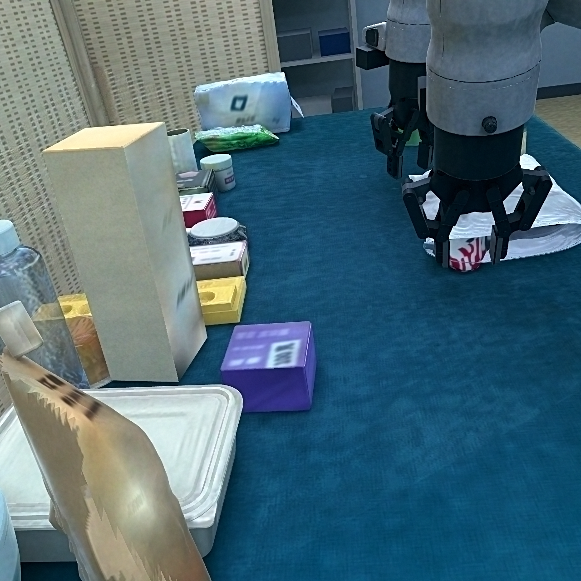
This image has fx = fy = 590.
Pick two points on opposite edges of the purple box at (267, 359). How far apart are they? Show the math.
True span ≈ 7.8 cm
Endpoints: (266, 323), (270, 411)
Span in the image = √((270 - 266)² + (411 - 323)²) = 88 px
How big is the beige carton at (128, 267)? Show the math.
True span ≈ 22.5 cm
Endpoints: (101, 126), (151, 381)
Span in the image = √((151 - 101)² + (381 - 126)²) = 260 px
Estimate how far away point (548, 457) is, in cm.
40.8
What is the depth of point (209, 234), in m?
0.759
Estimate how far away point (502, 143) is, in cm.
49.0
